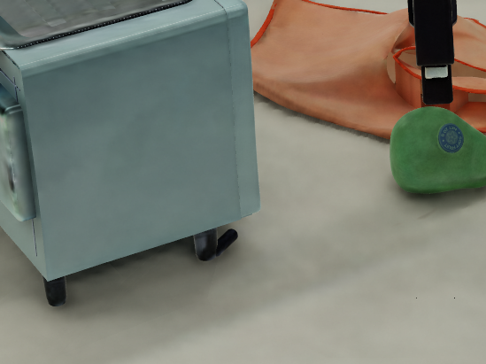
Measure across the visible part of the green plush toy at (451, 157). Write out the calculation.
Real size ≈ 6.1 cm
Endpoints: (445, 108), (455, 189)
Size in pixels = √((455 − 445)² + (189 − 108)²) = 82 px
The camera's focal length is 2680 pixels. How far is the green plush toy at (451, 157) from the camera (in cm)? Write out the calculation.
Depth = focal length × real size / size in pixels = 2680 × 6.1 / 82 = 199.4 cm
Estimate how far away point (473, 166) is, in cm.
202.3
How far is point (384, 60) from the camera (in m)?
2.139
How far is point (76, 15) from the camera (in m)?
1.897
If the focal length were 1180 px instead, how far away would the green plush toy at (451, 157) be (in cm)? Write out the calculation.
Depth = focal length × real size / size in pixels = 1180 × 6.1 / 82 = 87.8 cm
